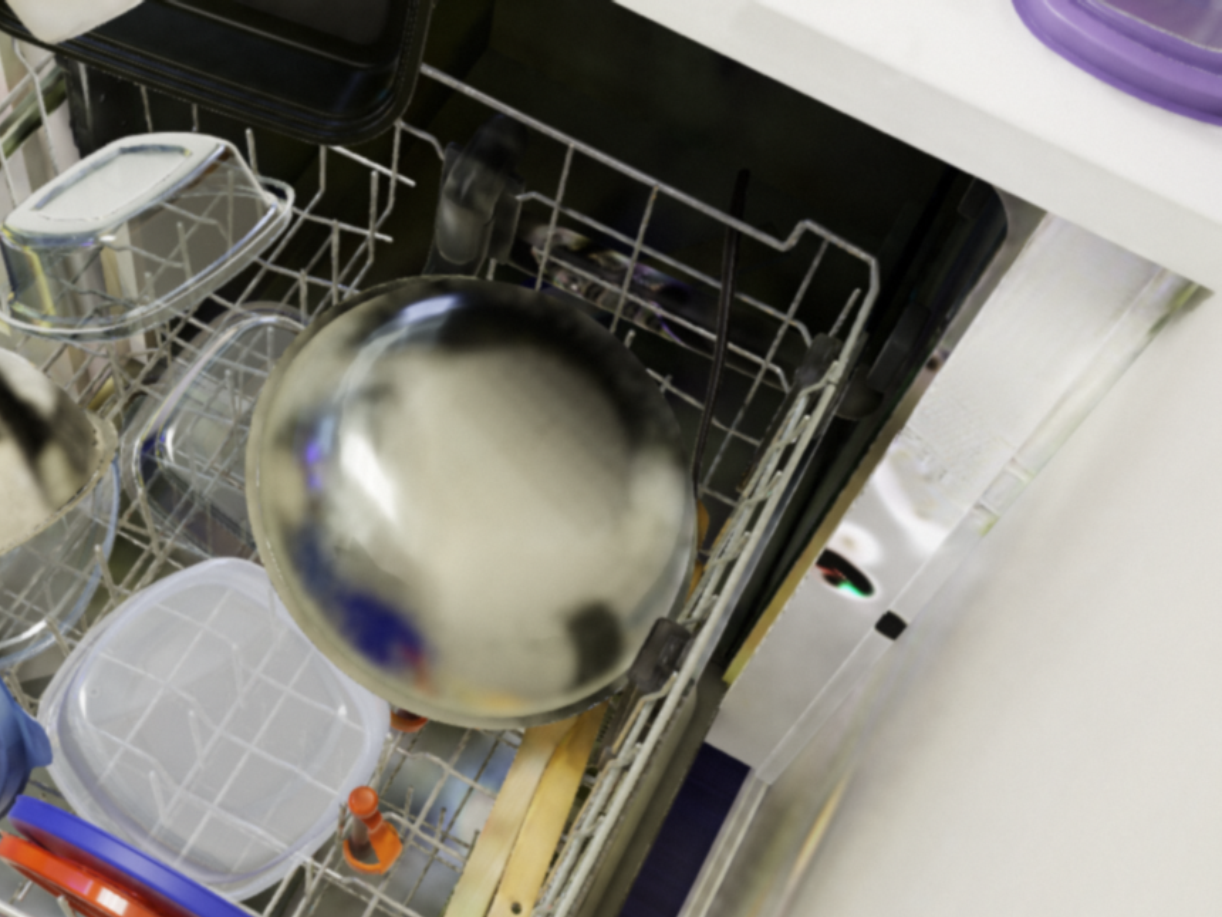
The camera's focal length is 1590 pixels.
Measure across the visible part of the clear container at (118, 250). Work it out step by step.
Physical size ≈ 18.3 cm
Edge pixels: (4, 321), (244, 160)
Size in the image = sqrt((244 - 4)^2 + (321 - 160)^2) = 289 px
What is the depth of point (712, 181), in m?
1.662
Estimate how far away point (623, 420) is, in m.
0.863
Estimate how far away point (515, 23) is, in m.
1.664
